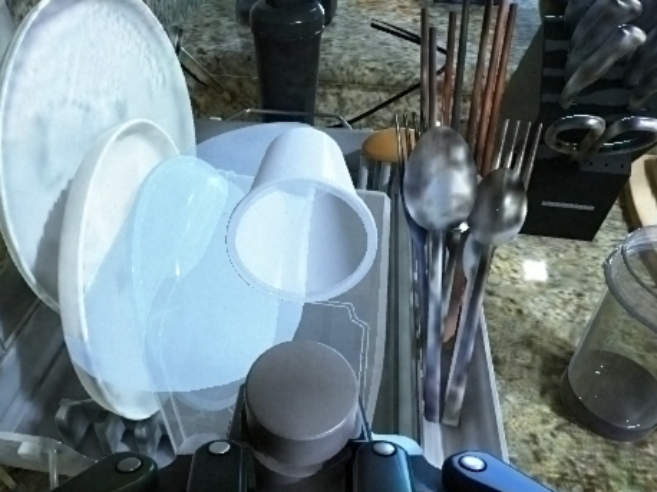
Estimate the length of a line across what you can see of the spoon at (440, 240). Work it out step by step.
Physical span ≈ 17.9 cm
Opposite edges: (440, 126), (440, 391)
Span in pixels = 391 − 126 = 265 px
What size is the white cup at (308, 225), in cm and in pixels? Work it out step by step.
Physical span ≈ 8.6 cm
Opposite edges: (270, 296), (344, 161)
Span in pixels = √((344 − 270)² + (296 − 161)²) = 154 px
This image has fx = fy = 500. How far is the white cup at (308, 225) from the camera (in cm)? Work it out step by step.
Depth = focal length × physical span ÷ span in pixels = 500 × 8.6 ÷ 154 = 27.9 cm
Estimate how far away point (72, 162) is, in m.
0.34
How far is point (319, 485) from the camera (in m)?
0.12
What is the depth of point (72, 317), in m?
0.25
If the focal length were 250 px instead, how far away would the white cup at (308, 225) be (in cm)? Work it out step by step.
Depth = focal length × physical span ÷ span in pixels = 250 × 8.6 ÷ 154 = 14.0 cm
